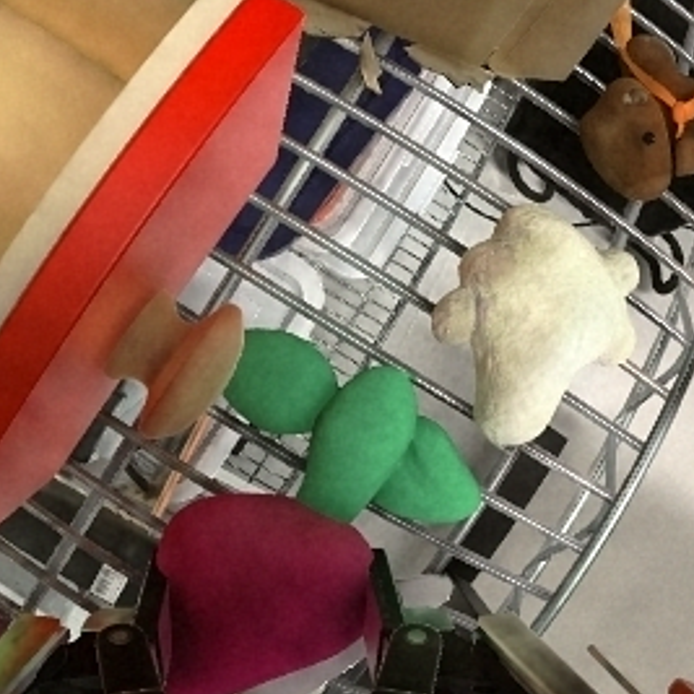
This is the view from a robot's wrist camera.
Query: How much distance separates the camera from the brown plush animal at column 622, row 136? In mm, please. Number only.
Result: 159
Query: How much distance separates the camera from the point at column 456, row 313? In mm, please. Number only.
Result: 159
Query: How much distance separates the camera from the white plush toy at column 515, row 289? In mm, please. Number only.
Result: 151
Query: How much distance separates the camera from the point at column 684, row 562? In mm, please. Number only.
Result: 1021
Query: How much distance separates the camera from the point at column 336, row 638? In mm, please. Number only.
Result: 147
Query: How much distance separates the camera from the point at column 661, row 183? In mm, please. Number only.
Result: 160
